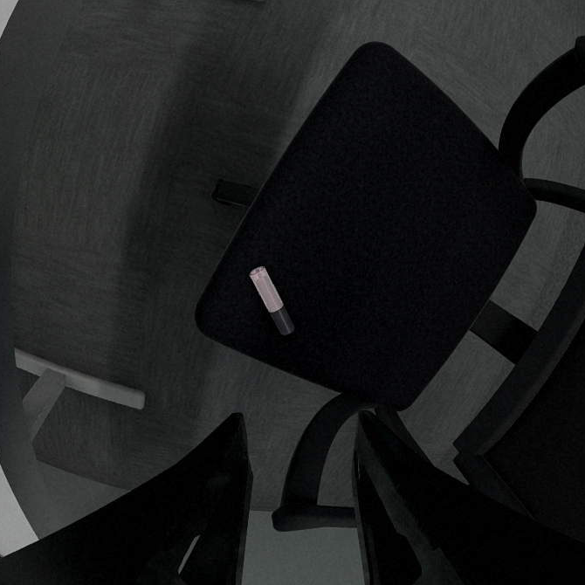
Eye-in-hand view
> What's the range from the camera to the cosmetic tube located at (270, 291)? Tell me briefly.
Estimated at 36.2 cm.
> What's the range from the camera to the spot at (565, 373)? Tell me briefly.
Estimated at 32.7 cm.
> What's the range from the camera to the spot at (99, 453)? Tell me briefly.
Estimated at 102.7 cm.
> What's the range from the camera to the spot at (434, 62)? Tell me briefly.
Estimated at 72.4 cm.
